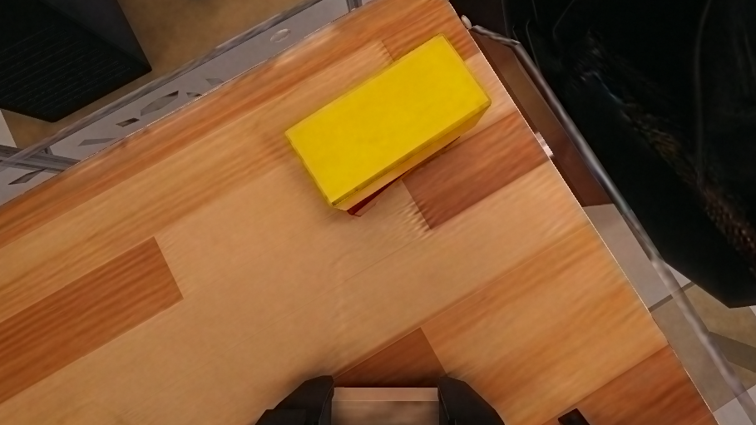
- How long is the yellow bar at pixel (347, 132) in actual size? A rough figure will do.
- 6 cm
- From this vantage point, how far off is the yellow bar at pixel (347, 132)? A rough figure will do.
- 12 cm
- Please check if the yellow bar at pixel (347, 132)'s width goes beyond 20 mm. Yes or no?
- yes
